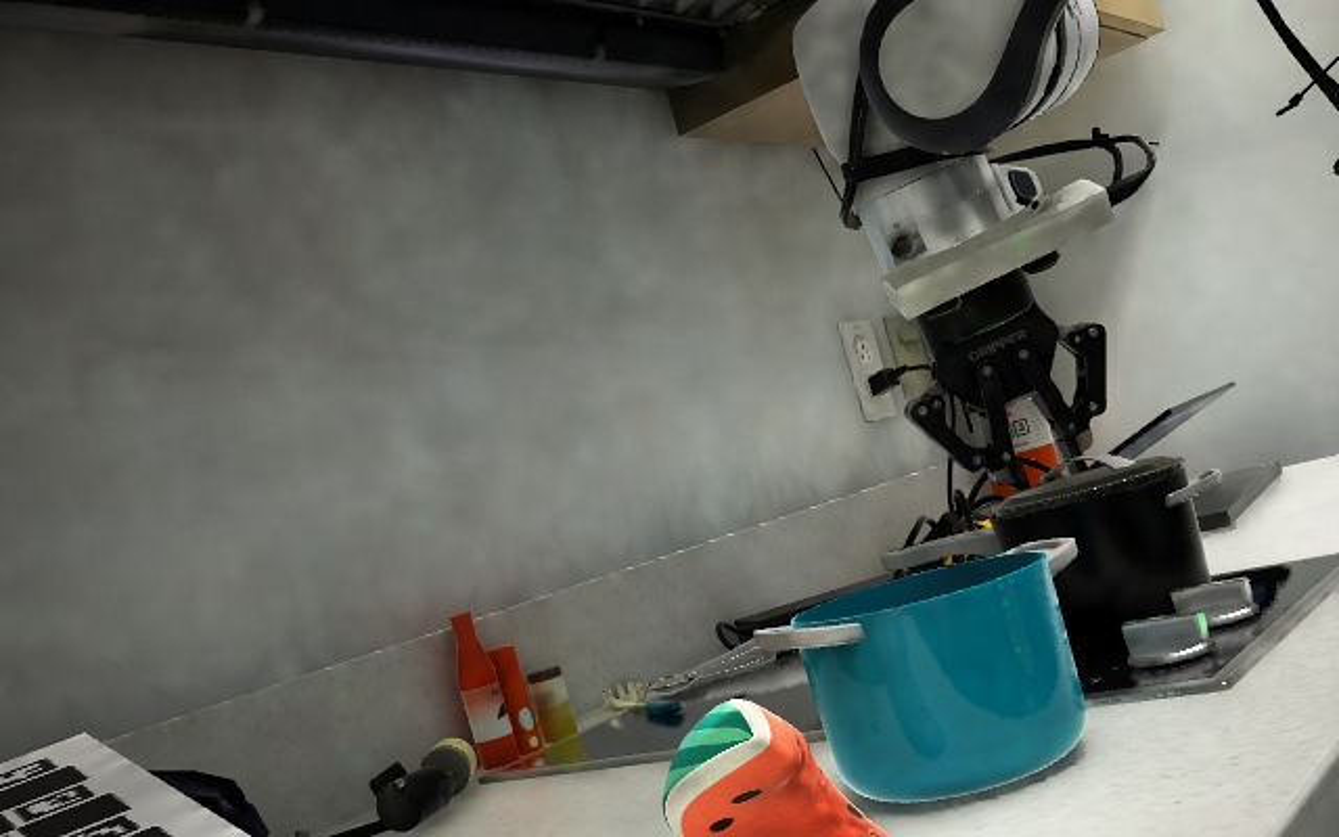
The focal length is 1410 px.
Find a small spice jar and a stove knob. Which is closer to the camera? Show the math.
Small spice jar: at (551, 676), depth ≈ 101.1 cm
Stove knob: at (1149, 639), depth ≈ 69.4 cm
Compare the depths: 69.4 < 101.1
Closer to the camera: stove knob
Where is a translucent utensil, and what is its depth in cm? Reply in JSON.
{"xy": [729, 660], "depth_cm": 107.3}
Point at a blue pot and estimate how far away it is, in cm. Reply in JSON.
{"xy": [900, 653], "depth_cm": 55.7}
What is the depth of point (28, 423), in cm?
82.2
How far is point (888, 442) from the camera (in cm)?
157.1
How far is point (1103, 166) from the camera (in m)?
1.675
